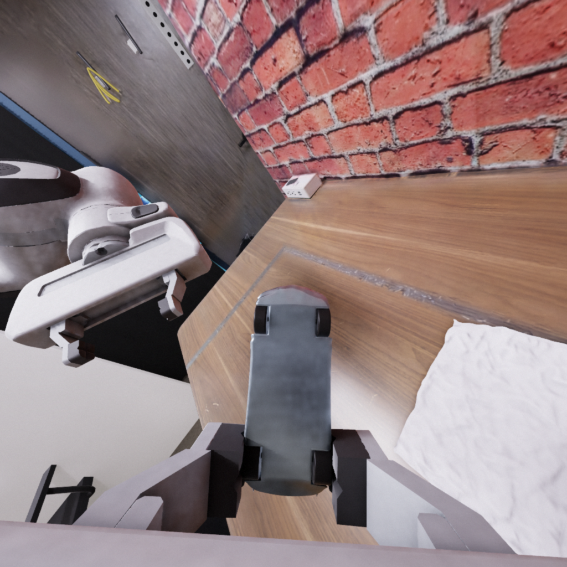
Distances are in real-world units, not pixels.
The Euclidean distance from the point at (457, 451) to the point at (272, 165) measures 96.6cm.
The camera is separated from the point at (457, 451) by 23.2cm.
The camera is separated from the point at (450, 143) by 39.5cm.
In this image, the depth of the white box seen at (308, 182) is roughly 70.5cm.
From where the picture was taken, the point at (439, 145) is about 41.1cm away.
